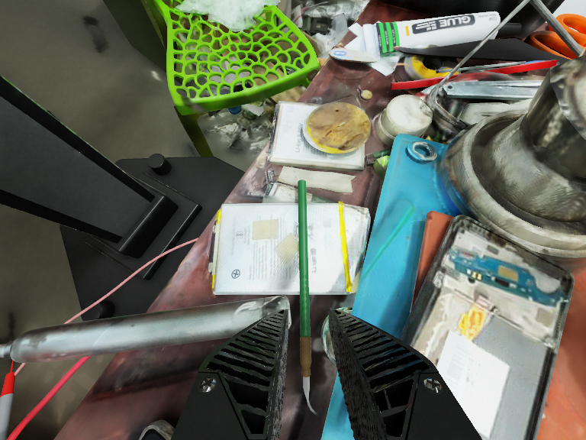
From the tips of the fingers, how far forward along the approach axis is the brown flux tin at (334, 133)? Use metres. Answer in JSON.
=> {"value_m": 0.103}
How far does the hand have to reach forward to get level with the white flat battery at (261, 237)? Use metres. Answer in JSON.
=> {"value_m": 0.056}
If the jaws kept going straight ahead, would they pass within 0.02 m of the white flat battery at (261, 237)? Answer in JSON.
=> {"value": false}
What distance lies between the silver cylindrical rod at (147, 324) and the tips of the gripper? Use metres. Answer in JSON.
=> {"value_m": 0.102}
